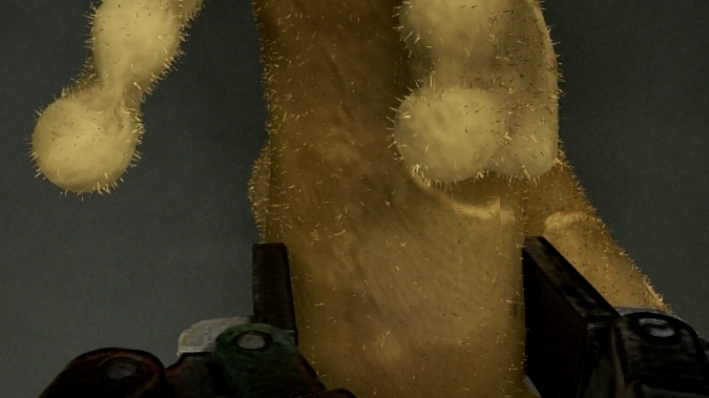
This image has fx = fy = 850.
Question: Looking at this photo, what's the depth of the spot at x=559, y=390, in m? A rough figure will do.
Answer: The camera is 0.15 m from the spot at x=559, y=390.

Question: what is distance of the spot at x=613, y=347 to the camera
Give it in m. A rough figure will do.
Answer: 0.13 m.

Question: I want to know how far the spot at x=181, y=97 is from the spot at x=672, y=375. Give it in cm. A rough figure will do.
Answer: Estimated: 18 cm.

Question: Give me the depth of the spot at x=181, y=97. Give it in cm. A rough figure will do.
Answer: 26 cm or so.

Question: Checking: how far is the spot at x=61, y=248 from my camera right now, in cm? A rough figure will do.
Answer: 27 cm.

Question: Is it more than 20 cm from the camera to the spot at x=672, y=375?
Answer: no

